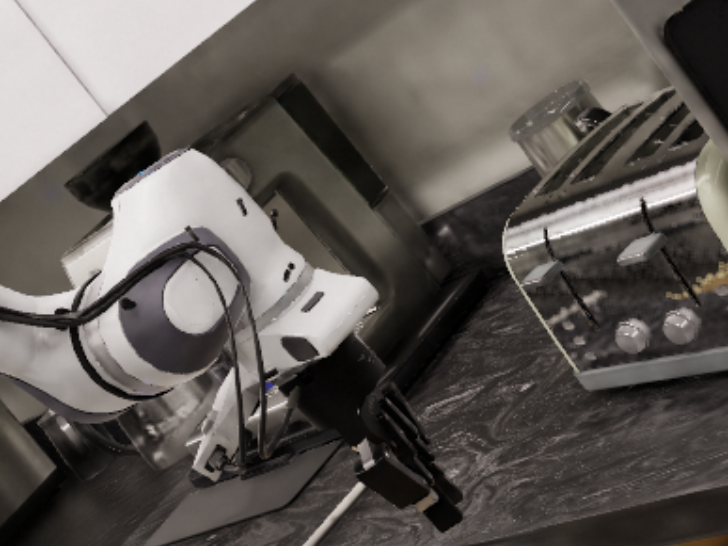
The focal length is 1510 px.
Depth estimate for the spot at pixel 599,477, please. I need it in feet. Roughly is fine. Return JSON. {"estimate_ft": 4}
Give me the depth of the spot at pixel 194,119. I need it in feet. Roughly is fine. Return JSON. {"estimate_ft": 7}
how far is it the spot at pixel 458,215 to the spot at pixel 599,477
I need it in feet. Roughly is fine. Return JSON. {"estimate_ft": 2}
